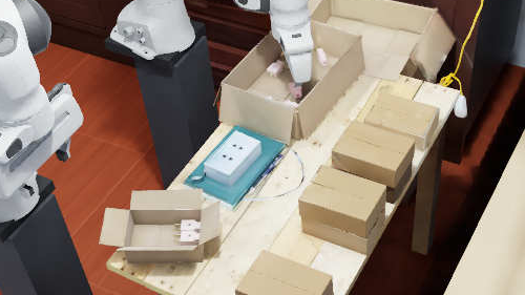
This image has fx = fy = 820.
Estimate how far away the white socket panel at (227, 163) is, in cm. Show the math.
Actual size ≈ 12.6 cm
Opposite edges: (213, 179), (251, 137)
Size in pixels = sqrt((251 - 213)^2 + (179 - 137)^2) = 57 px
Depth = focal length * actual size / size in pixels = 820 * 12.6 / 57 = 181.3 cm
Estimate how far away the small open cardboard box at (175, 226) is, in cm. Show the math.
Actual size ≈ 23.5 cm
Opposite edges: (102, 226), (219, 226)
Size in pixels = 219 - 102 = 117 px
Depth = focal length * actual size / size in pixels = 820 * 23.5 / 117 = 164.7 cm
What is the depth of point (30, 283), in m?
1.82
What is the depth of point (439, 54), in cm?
212.0
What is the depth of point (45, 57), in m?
3.07
